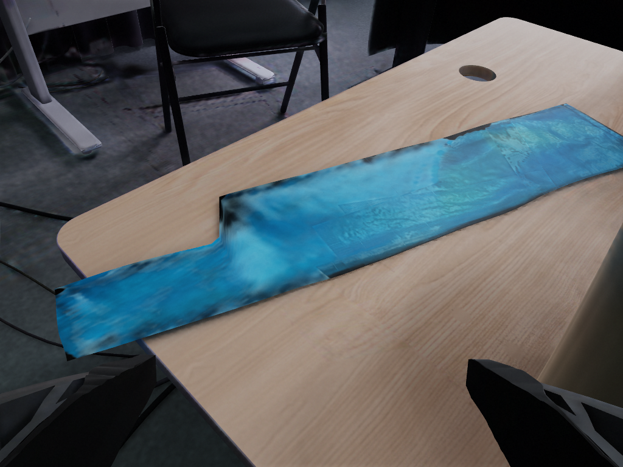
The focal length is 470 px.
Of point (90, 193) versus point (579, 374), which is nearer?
point (579, 374)

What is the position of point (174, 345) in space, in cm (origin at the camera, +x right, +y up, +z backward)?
(-9.1, -7.4, -31.0)

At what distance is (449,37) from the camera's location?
1.781 meters

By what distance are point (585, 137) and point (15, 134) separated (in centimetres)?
163.6

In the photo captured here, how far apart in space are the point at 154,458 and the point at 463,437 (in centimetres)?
71.8

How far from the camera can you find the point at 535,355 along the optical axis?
318mm

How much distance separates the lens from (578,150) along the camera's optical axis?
1.639 ft

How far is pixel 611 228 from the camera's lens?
16.40 inches

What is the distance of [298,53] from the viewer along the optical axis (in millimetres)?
1411

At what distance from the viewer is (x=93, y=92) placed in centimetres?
175.2

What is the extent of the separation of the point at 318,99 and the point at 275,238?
151.2 cm

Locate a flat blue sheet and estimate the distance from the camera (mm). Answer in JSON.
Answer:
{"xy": [502, 159], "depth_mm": 481}

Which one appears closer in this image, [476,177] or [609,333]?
[609,333]

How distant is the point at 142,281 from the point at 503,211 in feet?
1.027

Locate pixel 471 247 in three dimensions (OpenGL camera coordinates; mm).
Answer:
(134, -12, -390)

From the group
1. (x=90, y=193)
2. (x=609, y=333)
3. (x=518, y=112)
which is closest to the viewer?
(x=609, y=333)

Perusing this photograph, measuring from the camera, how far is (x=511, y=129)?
52.4cm

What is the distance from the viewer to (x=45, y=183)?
4.449 ft
